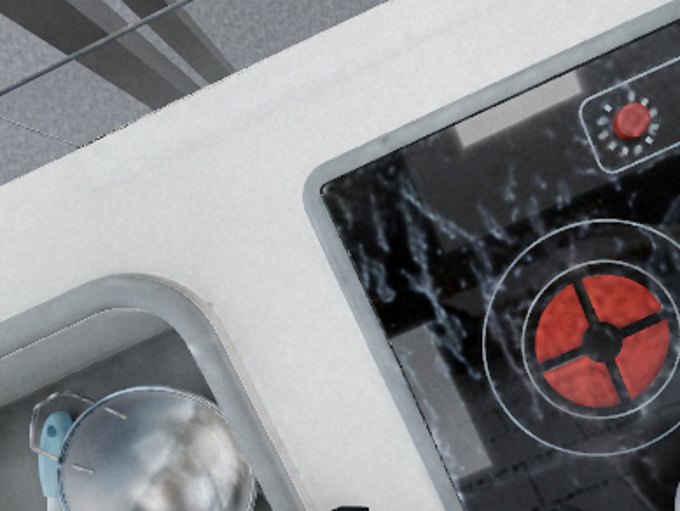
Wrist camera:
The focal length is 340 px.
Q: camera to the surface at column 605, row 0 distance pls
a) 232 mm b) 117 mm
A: b) 117 mm
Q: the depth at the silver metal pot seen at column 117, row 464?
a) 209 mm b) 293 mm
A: a) 209 mm
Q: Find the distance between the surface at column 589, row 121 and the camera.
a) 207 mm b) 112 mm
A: b) 112 mm
